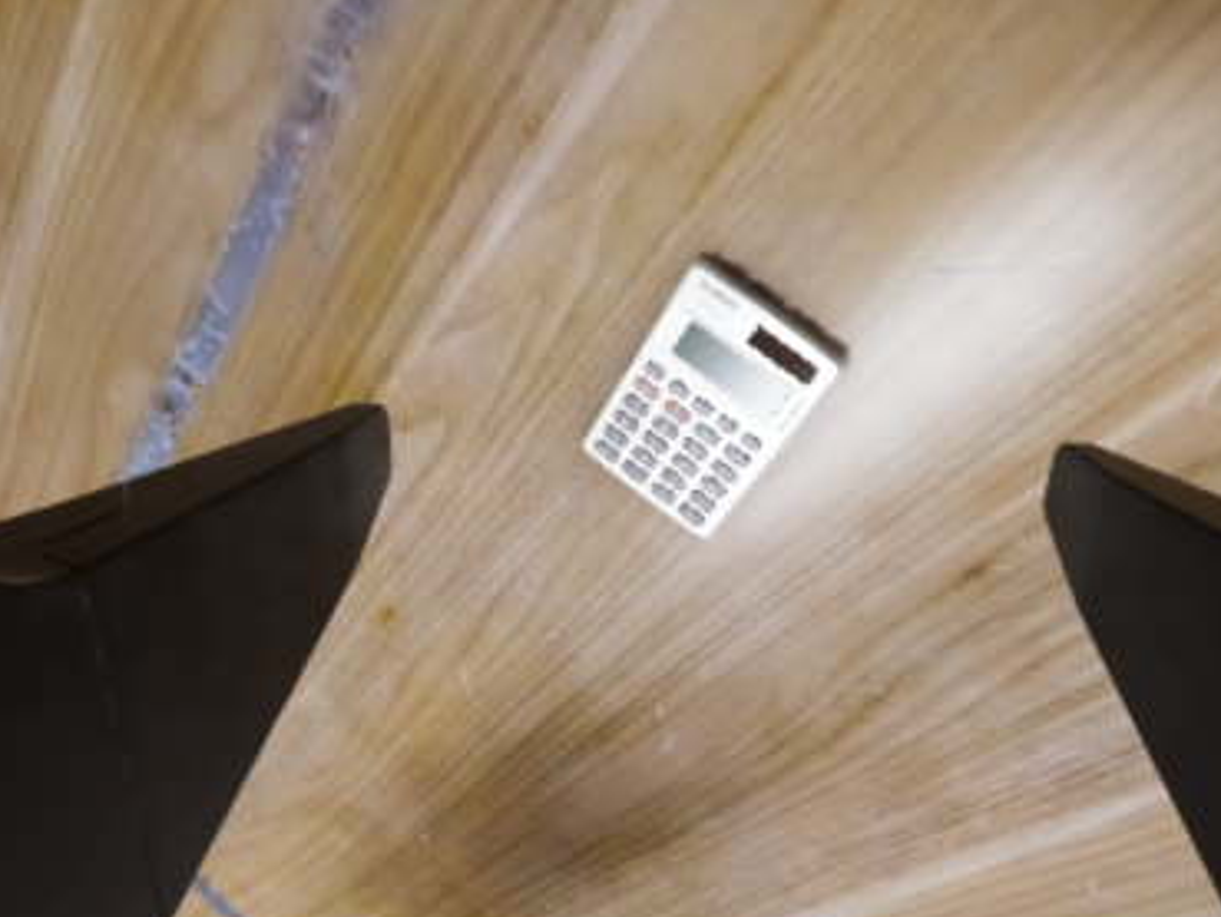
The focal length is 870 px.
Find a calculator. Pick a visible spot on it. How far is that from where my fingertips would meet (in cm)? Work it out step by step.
Where the fingertips would meet: pixel (719, 463), depth ≈ 11.4 cm
Calculator: pixel (660, 422), depth ≈ 28.6 cm
Forward = object depth − fingertip depth = 28.6 − 11.4 = 17.2 cm
Right of the fingertips ≈ -1.1 cm
Down from the fingertips ≈ 0.7 cm
Total distance = √(forward² + right² + down²) = √(17.2² + (-1.1)² + 0.7²) = 17.2 cm
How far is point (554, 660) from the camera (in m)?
0.363
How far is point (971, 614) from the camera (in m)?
0.279
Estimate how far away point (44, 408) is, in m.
0.434
